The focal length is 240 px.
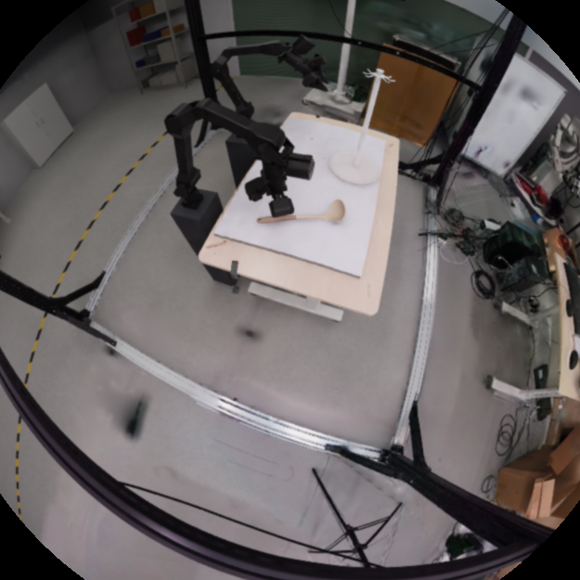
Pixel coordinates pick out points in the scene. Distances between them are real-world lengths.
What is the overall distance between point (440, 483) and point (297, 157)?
1.138 m

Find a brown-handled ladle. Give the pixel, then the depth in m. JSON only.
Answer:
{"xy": [337, 212], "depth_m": 0.796}

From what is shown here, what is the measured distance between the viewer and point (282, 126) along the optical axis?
1.010 metres

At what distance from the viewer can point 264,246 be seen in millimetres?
759

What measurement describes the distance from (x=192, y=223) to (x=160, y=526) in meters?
0.879

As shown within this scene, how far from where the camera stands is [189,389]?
1.160 m

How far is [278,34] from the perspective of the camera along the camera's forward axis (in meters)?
0.993

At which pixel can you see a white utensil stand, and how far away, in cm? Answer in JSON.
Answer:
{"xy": [366, 168], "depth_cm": 88.3}

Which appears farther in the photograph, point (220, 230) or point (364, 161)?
point (364, 161)

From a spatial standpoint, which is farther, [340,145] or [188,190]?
[340,145]

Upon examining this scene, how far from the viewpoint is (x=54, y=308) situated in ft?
3.145

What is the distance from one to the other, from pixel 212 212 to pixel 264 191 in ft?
1.107

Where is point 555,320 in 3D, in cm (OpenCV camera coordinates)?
(186.5, 21.2, 97.7)

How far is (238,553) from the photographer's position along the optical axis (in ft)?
0.641

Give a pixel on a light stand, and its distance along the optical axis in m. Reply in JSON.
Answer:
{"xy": [361, 547], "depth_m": 0.578}

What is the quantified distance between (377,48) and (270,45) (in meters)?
0.973

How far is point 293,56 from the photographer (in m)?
0.585

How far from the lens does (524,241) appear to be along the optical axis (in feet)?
3.775

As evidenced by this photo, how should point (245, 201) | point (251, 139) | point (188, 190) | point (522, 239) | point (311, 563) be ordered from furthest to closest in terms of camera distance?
point (522, 239), point (245, 201), point (188, 190), point (251, 139), point (311, 563)

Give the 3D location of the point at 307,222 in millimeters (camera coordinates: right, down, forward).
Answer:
(58, -225, 791)
